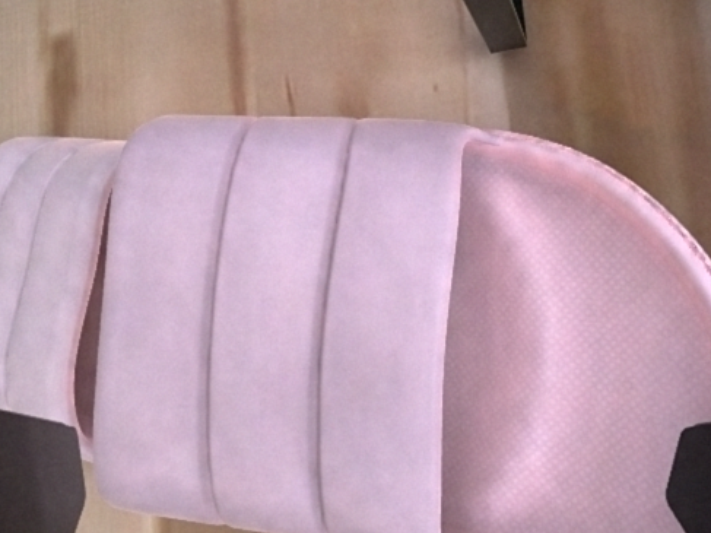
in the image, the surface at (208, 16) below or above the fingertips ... above
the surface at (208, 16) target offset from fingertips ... left 4.1 cm, up 2.6 cm and forward 20.5 cm
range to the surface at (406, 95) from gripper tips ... 16.3 cm
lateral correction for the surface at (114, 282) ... left
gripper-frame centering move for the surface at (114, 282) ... left 4.9 cm and down 1.1 cm
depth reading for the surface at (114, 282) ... 15.9 cm
